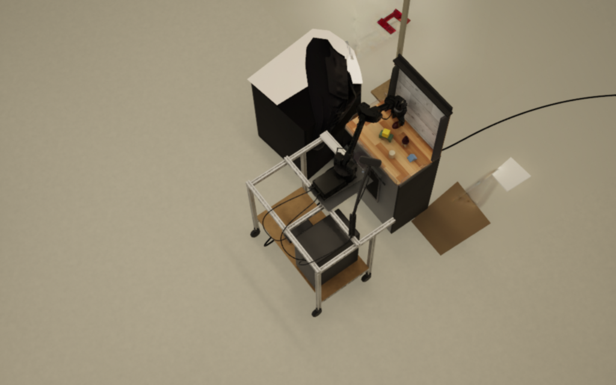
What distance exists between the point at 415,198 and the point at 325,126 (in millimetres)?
561

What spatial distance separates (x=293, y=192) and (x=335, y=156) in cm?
56.7

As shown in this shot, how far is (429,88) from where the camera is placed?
341.3cm

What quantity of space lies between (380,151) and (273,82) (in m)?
0.66

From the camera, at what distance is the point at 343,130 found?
4197 millimetres

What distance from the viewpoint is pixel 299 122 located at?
385.8 cm

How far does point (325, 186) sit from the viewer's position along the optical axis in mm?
3555

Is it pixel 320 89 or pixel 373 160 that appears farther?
pixel 320 89

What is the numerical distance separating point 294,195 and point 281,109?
44.1cm

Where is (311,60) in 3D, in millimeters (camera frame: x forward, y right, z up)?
(3992, 16, 646)

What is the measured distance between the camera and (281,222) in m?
3.55

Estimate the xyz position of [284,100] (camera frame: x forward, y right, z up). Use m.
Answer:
(3.915, -0.114, 0.440)

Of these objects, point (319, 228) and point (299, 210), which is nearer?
point (319, 228)

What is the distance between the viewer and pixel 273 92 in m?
3.94

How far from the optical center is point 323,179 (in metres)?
3.57

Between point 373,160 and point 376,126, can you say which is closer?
point 373,160

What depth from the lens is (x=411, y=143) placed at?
373.4 centimetres
